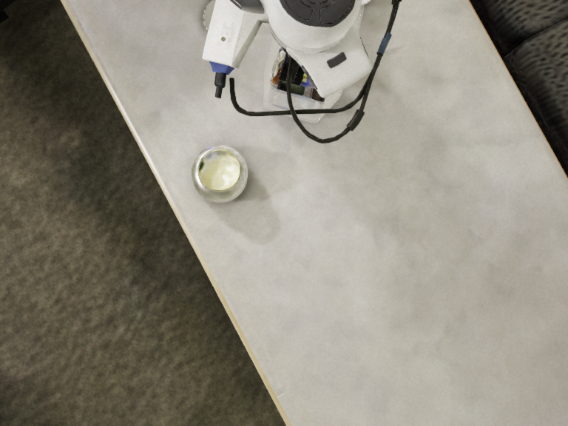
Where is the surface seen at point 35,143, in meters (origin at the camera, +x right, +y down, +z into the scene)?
(-0.519, -0.146, 1.416)

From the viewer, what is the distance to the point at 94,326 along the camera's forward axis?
4.569 ft

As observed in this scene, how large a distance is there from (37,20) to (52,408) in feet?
2.651

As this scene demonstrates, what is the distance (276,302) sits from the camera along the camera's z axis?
0.986 meters

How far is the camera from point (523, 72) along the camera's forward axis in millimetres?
1180

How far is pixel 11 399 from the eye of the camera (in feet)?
4.483

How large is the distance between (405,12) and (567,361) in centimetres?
58.0

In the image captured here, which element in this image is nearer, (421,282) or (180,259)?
(421,282)

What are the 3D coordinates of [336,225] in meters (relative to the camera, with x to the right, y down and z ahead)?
(0.077, 0.018, 1.004)

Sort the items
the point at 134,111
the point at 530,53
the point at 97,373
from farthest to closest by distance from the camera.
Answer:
the point at 97,373
the point at 530,53
the point at 134,111

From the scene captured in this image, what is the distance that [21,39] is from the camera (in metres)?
1.433

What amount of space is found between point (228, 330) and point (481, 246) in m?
0.604

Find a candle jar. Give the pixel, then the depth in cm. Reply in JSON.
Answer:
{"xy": [221, 169], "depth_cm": 95.0}

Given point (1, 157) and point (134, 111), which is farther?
point (1, 157)

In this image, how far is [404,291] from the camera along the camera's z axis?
1004mm

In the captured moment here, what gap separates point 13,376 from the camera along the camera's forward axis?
1.371 meters

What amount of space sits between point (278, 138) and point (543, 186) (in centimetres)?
41.1

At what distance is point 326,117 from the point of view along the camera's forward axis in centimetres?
101.7
